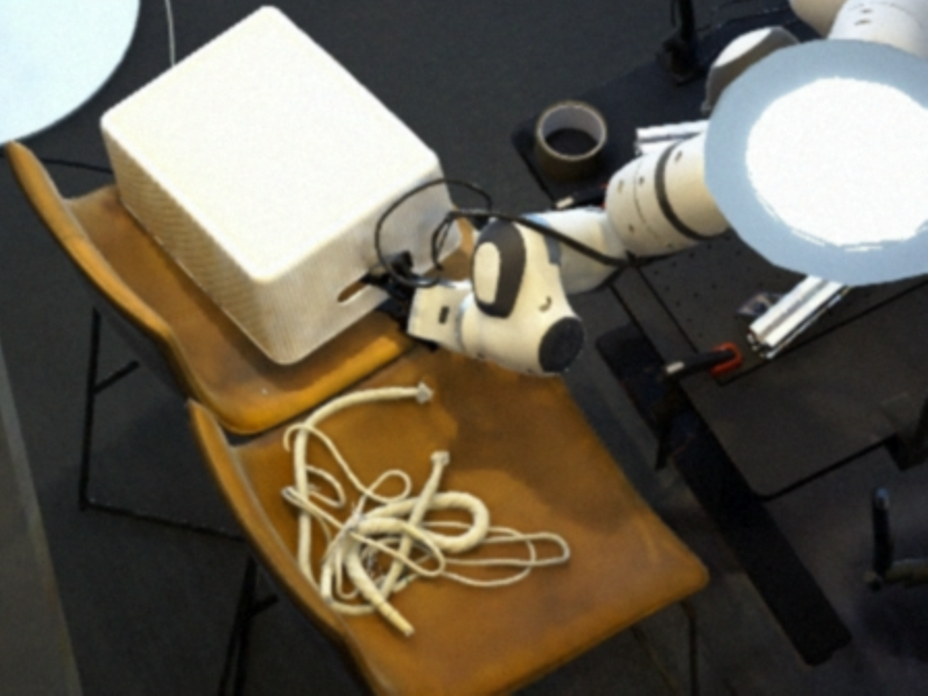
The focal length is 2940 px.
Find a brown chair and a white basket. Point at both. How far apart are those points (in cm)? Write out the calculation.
Brown chair: pixel (545, 473), depth ≈ 355.8 cm
White basket: pixel (291, 125), depth ≈ 357.5 cm
Difference across the image ≈ 52.2 cm
Depth difference = 357.5 − 355.8 = 1.7 cm
Straight-line distance = √(difference across the image² + depth difference²) = √(52.2² + 1.7²) = 52.2 cm
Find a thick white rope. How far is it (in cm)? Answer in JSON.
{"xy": [460, 543], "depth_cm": 349.5}
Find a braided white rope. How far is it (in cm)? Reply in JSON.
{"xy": [392, 392], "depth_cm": 357.9}
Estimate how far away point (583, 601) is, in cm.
344.4
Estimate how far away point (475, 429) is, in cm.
358.3
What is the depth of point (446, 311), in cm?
338.8
